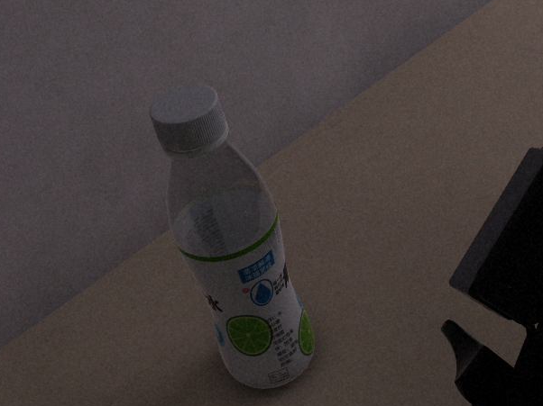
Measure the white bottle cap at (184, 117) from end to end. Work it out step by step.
Physical size ~ 4.0 cm
Endpoints: (154, 128), (220, 106)
Apparent size = sqrt((220 - 154)**2 + (128 - 106)**2) = 70 px
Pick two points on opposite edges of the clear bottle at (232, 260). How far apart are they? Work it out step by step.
Physical size ~ 6.1 cm
Endpoints: (192, 275), (283, 242)
Apparent size = sqrt((283 - 192)**2 + (275 - 242)**2) = 97 px
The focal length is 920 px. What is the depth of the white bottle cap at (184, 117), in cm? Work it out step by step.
Depth = focal length * physical size / apparent size = 920 * 4.0 / 70 = 52.6 cm
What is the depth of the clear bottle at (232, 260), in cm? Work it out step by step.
Depth = focal length * physical size / apparent size = 920 * 6.1 / 97 = 57.9 cm
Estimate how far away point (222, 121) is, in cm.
53.3
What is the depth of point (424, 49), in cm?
95.2
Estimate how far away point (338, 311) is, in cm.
70.2
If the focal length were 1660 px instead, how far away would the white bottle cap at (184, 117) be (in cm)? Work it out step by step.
Depth = focal length * physical size / apparent size = 1660 * 4.0 / 70 = 94.9 cm
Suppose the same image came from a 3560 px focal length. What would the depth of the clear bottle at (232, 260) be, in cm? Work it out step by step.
Depth = focal length * physical size / apparent size = 3560 * 6.1 / 97 = 223.9 cm
